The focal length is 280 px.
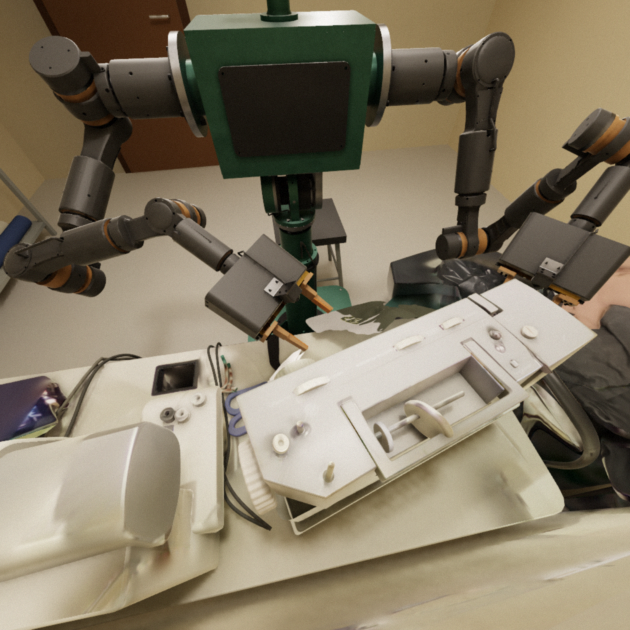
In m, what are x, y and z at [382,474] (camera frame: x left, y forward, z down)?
(-0.054, 0.222, 0.126)

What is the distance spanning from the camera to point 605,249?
0.419m

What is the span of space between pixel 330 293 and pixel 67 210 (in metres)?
1.035

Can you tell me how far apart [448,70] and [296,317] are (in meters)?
0.827

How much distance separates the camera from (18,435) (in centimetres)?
47.6

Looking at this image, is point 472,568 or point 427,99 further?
point 427,99

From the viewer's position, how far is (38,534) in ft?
0.720

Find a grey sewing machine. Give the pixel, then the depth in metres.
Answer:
(305, 472), 0.225 metres

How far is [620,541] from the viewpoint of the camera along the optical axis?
0.305 meters

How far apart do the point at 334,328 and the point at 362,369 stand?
33.4cm

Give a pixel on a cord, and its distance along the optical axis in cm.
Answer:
(88, 384), 56.1 cm

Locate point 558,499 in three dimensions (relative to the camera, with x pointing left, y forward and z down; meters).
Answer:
(-0.399, 0.461, 0.301)

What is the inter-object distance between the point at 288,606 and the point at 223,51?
0.822 meters

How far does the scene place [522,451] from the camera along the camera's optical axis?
50.4 cm

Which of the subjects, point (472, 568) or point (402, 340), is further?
point (472, 568)

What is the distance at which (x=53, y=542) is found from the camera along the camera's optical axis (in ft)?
0.716

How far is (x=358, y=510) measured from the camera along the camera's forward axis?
453 millimetres

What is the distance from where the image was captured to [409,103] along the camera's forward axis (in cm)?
62.0

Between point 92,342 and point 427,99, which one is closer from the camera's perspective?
point 427,99
